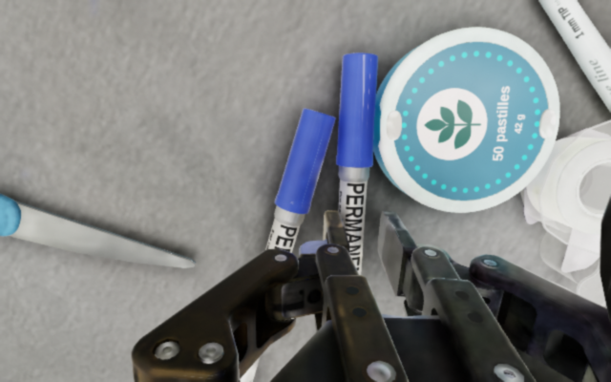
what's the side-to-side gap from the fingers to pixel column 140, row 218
left by 10.9 cm
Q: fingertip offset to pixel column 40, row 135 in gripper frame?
left by 15.3 cm, up by 4.4 cm, forward by 1.5 cm
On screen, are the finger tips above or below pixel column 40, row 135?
below
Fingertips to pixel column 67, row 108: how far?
15.0 cm
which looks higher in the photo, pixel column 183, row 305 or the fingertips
the fingertips
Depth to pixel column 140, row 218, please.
17.8 cm
